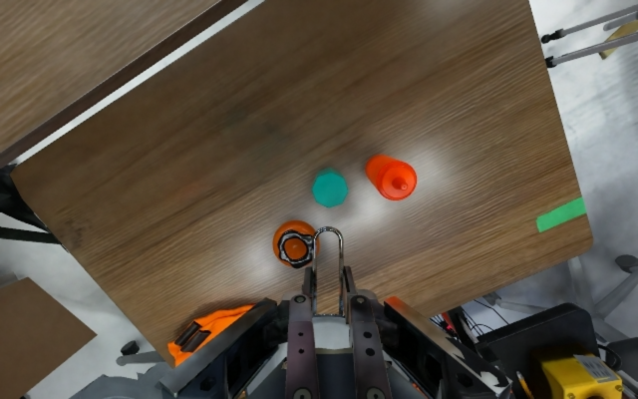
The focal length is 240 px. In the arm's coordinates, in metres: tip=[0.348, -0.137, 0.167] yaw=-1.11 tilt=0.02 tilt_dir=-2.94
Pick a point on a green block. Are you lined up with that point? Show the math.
Green block: at (330, 190)
Spot straight below the gripper: (324, 220)
Error right in the picture ≈ 0.005 m
Error up in the picture ≈ 0.050 m
Picture right, in the arm's axes = (cos(yaw), sin(yaw)) = (cos(-1.11), sin(-1.11)) = (0.445, -0.896)
Picture up, in the arm's axes = (-sin(yaw), cos(yaw)) = (0.896, 0.445)
Move = error right × picture right + error up × picture up = 0.005 × (0.445, -0.896) + 0.050 × (0.896, 0.445) = (0.047, 0.018) m
Goal = tip + move = (0.348, -0.137) + (0.047, 0.018) = (0.395, -0.119) m
Length of the move = √(0.047² + 0.018²) = 0.050 m
Lined up (within 0.02 m)? 0.050 ≥ 0.02, so no
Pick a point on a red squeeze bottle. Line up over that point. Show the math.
Red squeeze bottle: at (402, 184)
Spot straight below the gripper: (324, 220)
Error right in the picture ≈ 0.057 m
Error up in the picture ≈ 0.071 m
Picture right, in the arm's axes = (cos(yaw), sin(yaw)) = (cos(-1.11), sin(-1.11)) = (0.445, -0.896)
Picture up, in the arm's axes = (-sin(yaw), cos(yaw)) = (0.896, 0.445)
Move = error right × picture right + error up × picture up = 0.057 × (0.445, -0.896) + 0.071 × (0.896, 0.445) = (0.089, -0.019) m
Goal = tip + move = (0.348, -0.137) + (0.089, -0.019) = (0.437, -0.156) m
Length of the move = √(0.089² + (-0.019)²) = 0.091 m
Lined up before moving (within 0.02 m)? 0.091 ≥ 0.02, so no
